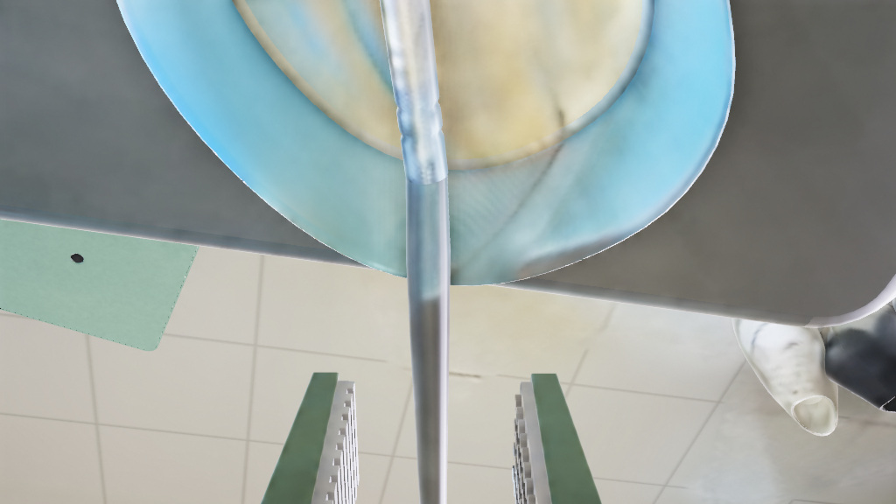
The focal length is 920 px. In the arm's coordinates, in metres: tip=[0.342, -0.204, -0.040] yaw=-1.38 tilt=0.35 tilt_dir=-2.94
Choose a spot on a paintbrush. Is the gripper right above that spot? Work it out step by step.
Paintbrush: at (432, 405)
Spot straight below the gripper: (435, 375)
Error right in the picture ≈ -0.001 m
Error up in the picture ≈ -0.008 m
Picture right, in the arm's axes = (cos(yaw), sin(yaw)) = (cos(-1.38), sin(-1.38)) = (0.190, -0.982)
Picture up, in the arm's axes = (-sin(yaw), cos(yaw)) = (0.982, 0.190)
Move = error right · picture right + error up · picture up = -0.001 · (0.190, -0.982) + (-0.008) · (0.982, 0.190) = (-0.008, -0.001) m
Goal = tip + move = (0.342, -0.204) + (-0.008, -0.001) = (0.334, -0.205) m
Distance to move = √((-0.008)² + (-0.001)²) = 0.008 m
Lined up (within 0.02 m)? 0.008 < 0.02, so yes
